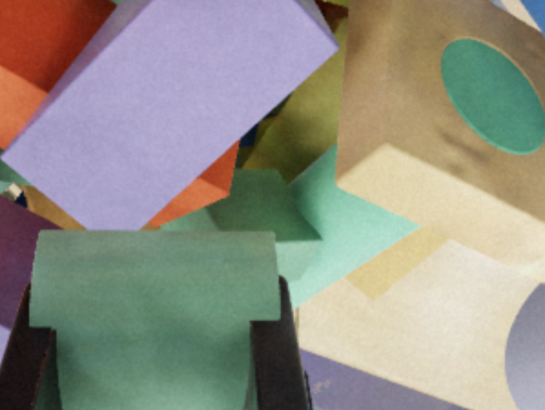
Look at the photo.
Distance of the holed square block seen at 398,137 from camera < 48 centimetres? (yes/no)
Yes
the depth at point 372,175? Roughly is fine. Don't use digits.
Twenty centimetres
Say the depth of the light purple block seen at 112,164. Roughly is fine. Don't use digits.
Eighteen centimetres
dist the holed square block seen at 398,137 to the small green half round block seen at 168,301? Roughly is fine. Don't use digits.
Ten centimetres
